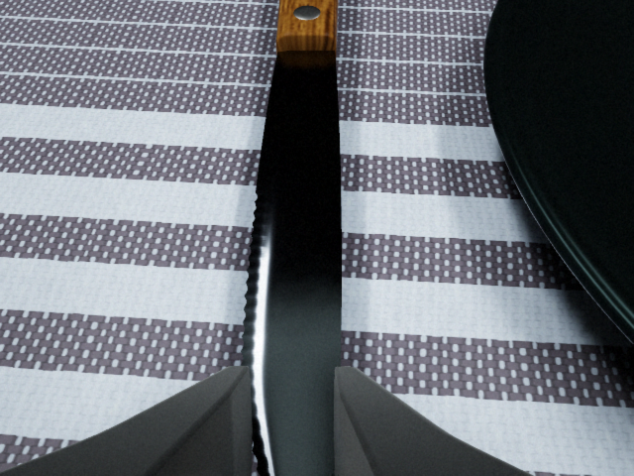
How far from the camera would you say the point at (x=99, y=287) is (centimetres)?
11.3 cm
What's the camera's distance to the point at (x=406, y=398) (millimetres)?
99 mm
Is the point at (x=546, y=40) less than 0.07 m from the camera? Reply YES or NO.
NO
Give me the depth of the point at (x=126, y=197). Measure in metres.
0.127 m
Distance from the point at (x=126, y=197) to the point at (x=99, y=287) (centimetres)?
2.3 cm
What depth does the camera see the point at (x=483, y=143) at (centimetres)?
13.8 cm
